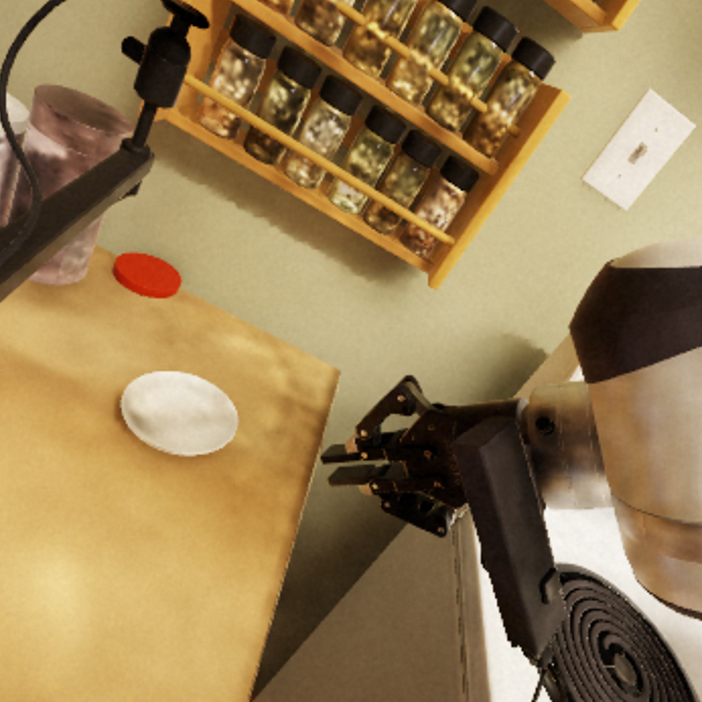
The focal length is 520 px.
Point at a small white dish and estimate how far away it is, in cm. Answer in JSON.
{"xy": [155, 412], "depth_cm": 48.3}
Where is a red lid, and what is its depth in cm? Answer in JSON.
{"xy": [157, 283], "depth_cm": 61.4}
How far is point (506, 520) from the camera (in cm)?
28.7
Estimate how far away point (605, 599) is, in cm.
63.2
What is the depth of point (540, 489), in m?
0.34
